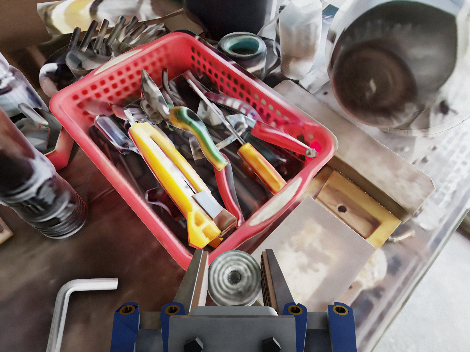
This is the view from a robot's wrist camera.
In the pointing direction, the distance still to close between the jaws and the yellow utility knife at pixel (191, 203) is 11.0 cm.
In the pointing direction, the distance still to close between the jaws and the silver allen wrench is 9.6 cm.
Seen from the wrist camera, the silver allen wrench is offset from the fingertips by 15.0 cm to the left.
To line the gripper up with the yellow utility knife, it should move 4.2 cm to the left and 0.2 cm up.
